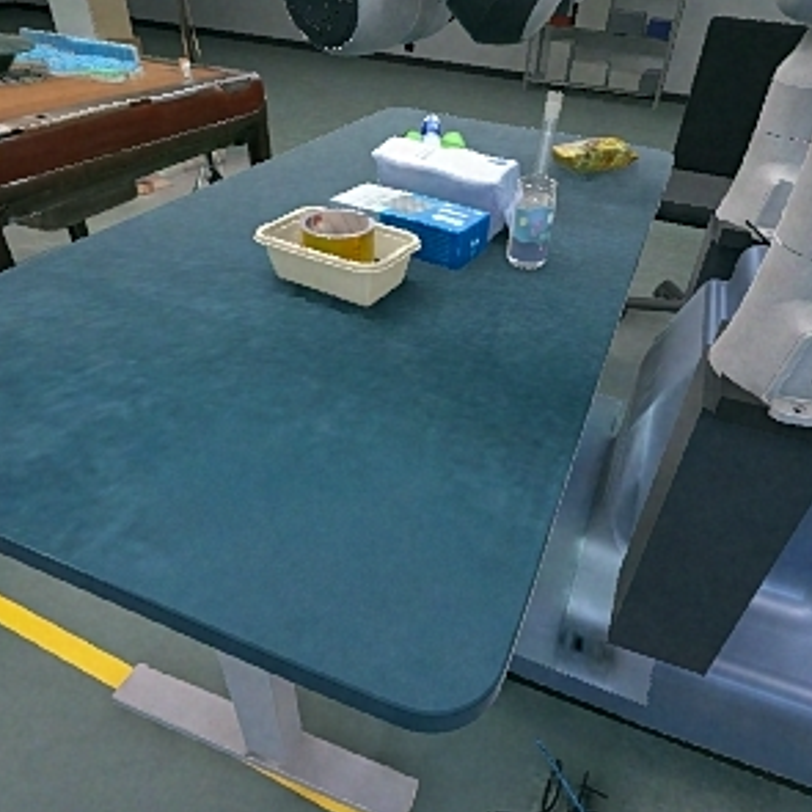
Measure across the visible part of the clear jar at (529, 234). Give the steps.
Physical size ≈ 10.4 cm
Edges: (524, 266), (537, 187)
Size in pixels = √((537 - 524)² + (266 - 187)²) = 80 px
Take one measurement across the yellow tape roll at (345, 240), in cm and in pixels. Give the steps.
Physical size ≈ 8.6 cm
Edges: (300, 236), (373, 236)
Size in pixels = 373 - 300 = 73 px
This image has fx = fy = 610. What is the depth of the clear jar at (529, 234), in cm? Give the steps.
Depth = focal length · physical size / size in pixels = 610 · 10.4 / 80 = 79.3 cm
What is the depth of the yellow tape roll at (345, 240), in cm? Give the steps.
Depth = focal length · physical size / size in pixels = 610 · 8.6 / 73 = 71.9 cm
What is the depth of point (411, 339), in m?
0.695
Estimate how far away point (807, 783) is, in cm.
93.4
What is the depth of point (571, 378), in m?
0.656
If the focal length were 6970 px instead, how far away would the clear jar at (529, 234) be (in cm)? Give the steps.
Depth = focal length · physical size / size in pixels = 6970 · 10.4 / 80 = 906.1 cm
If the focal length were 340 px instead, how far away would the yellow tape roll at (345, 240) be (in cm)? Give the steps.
Depth = focal length · physical size / size in pixels = 340 · 8.6 / 73 = 40.1 cm
